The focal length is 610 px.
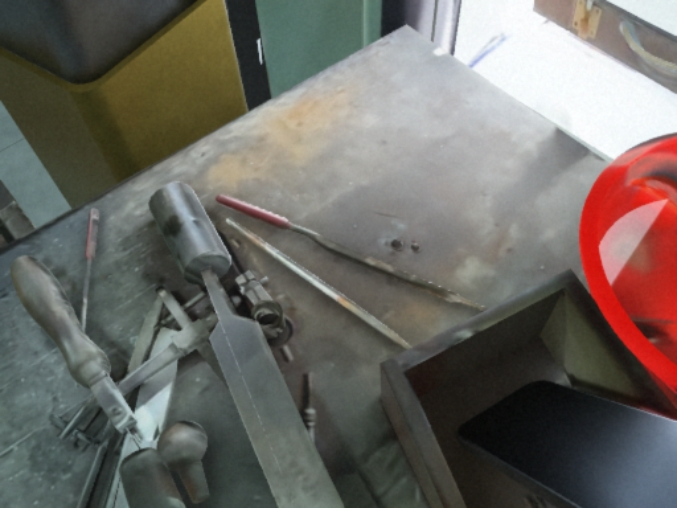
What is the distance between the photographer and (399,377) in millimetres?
285

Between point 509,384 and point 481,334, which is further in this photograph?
point 509,384

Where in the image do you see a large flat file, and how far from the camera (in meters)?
(275, 414), 0.313 meters

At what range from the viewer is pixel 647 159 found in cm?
33.7

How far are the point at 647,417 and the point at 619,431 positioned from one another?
1.4 centimetres

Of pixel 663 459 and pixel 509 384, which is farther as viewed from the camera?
pixel 509 384

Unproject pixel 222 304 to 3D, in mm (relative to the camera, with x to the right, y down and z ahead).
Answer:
(-68, 30, 359)

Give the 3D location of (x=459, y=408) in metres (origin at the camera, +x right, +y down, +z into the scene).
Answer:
(0.067, 0.085, 0.336)

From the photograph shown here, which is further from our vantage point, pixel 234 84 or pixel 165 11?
pixel 234 84

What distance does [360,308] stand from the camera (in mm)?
375

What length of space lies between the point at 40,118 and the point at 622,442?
0.48 meters

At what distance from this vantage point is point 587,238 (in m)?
0.31

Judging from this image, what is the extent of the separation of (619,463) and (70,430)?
272 mm

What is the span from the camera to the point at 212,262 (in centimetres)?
37.8

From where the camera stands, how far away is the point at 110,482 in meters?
0.32

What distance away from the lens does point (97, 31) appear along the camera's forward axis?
418mm

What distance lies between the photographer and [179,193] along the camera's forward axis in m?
0.40

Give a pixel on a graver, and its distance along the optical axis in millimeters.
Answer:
[175, 443], 318 millimeters

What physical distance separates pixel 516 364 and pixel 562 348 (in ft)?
0.09

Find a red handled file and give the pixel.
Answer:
[262,213]
